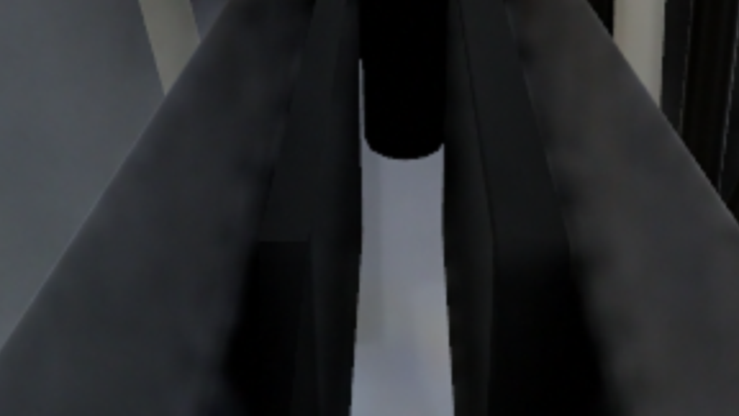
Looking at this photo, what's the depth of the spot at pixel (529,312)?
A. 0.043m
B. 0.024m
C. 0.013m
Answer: A. 0.043m
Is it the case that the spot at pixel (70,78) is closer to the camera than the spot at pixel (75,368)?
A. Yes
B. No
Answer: B. No
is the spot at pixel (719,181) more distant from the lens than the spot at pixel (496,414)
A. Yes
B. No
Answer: A. Yes
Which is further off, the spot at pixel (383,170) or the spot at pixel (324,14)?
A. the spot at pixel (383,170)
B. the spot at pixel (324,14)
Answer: A. the spot at pixel (383,170)
